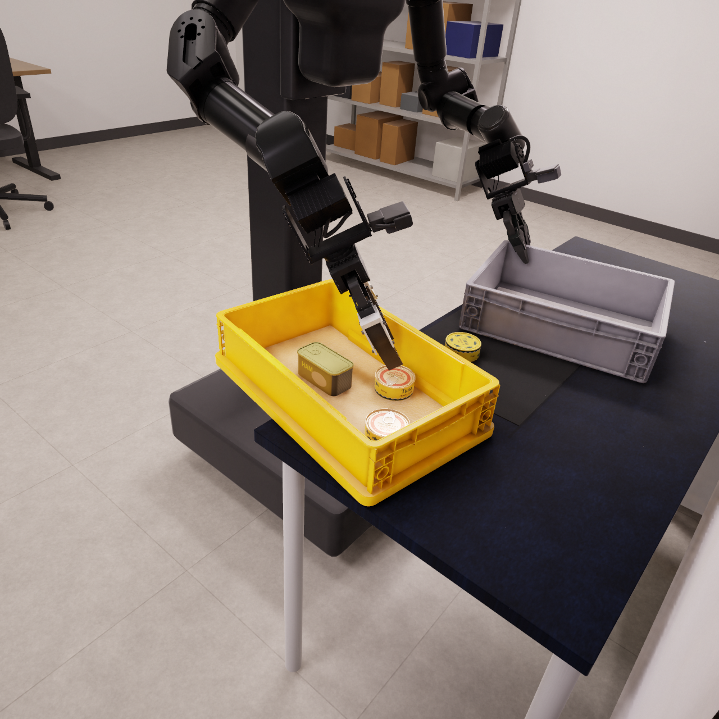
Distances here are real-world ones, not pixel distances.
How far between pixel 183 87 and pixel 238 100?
0.084 metres

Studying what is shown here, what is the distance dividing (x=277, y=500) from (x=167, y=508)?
40.6 cm

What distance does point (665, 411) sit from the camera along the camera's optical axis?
108.9cm

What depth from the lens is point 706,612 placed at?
1.611ft

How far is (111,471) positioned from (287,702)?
95.3 centimetres

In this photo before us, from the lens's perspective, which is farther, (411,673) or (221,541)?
(221,541)

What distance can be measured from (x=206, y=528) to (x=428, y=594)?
0.668 meters

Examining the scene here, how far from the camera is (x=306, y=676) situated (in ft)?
4.590

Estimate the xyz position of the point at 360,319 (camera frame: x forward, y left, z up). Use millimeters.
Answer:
(917, -2, 62)

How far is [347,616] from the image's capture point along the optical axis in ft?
5.034

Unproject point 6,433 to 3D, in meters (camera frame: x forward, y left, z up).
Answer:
(2.028, 1.216, -0.254)

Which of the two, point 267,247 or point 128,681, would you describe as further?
point 267,247

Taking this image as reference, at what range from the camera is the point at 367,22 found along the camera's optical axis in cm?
125.3

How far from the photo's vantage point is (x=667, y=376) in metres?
1.189

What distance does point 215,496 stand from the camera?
185.0cm

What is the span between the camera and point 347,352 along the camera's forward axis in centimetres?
117.9

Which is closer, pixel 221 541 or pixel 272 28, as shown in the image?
pixel 272 28
